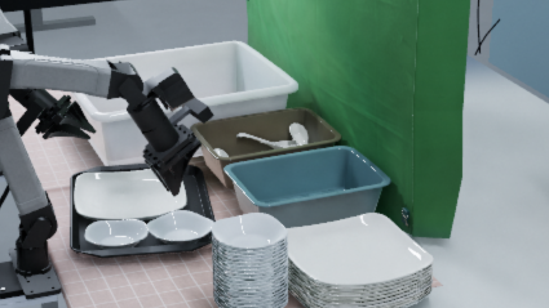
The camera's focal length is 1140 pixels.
The spot at pixel 164,228 is at a depth of 232 cm.
The z-distance from the camera to the spot at pixel 280,188 is 248 cm.
Of the spot at pixel 305,107 and the spot at pixel 398,306, the shallower in depth is the spot at pixel 398,306.
Measured from the camera, the closer of the spot at pixel 292,59 and the spot at pixel 381,230 is the spot at pixel 381,230.
The depth of the spot at pixel 278,297 is 202 cm.
